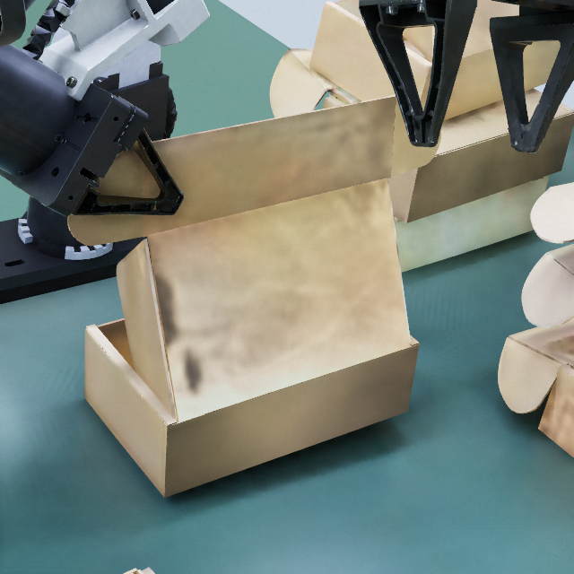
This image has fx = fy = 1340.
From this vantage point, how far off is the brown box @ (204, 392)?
Approximately 78.2 centimetres.
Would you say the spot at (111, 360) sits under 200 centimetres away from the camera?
Yes.
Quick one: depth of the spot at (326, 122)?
Approximately 79.7 centimetres.
